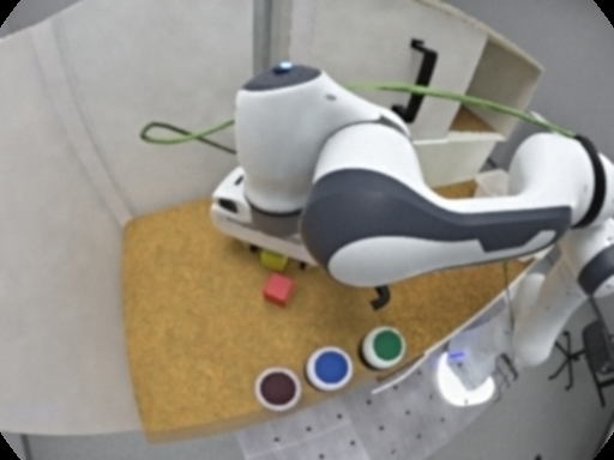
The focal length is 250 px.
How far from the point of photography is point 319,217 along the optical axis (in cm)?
15.7

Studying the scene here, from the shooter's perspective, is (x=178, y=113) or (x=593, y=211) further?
(x=178, y=113)

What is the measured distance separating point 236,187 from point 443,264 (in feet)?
0.789

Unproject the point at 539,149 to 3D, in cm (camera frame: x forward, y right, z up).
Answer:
(16.9, 23.3, 8.1)

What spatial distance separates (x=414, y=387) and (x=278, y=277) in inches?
24.82

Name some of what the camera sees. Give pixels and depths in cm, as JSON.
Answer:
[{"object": "button", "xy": [336, 369], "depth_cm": 28.3}, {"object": "red block", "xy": [282, 289], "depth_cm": 35.7}]

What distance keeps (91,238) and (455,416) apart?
3.440 feet

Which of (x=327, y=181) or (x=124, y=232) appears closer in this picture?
(x=327, y=181)

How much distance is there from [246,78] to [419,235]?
0.347 meters

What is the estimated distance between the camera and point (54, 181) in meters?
0.207

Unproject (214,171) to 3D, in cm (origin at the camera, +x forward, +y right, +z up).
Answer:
(45.6, -17.8, 11.2)

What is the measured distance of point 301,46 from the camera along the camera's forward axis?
35.8 centimetres

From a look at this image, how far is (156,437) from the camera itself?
227 millimetres

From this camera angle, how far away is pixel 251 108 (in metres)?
0.177

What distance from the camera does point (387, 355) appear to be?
298 mm

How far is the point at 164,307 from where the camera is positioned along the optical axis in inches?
13.85

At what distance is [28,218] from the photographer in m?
0.150

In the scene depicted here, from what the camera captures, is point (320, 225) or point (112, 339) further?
point (112, 339)
